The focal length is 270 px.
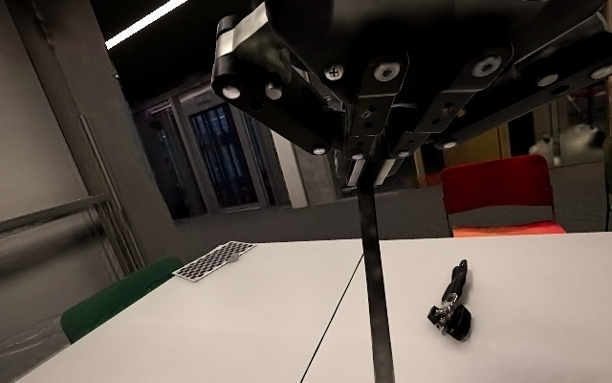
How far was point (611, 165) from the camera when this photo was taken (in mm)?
1214

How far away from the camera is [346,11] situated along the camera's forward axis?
6.2 cm

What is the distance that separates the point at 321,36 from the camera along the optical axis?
0.224 feet

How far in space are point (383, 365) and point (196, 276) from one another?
3.307 feet

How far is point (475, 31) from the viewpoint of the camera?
66 millimetres

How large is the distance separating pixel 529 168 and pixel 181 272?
5.561 ft

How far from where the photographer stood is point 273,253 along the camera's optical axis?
41.41 inches

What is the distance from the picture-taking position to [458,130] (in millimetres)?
109

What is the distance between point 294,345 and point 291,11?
0.615 m

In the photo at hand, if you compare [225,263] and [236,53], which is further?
[225,263]

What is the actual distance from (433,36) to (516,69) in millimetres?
44

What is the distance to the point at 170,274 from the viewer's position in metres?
1.252

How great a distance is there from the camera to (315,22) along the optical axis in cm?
6.5

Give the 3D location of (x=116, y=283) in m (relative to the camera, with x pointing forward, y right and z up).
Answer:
(1.084, -0.769, -0.374)

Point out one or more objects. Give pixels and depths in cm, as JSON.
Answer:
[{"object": "red chair", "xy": [509, 184], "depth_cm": 139.7}, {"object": "black can opener", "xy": [463, 324], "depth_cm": 47.6}]

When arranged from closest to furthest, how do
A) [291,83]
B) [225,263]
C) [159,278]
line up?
[291,83] → [225,263] → [159,278]

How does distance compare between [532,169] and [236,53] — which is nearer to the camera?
[236,53]

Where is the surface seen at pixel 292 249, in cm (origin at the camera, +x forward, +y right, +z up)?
(104.0, -5.4, -22.5)
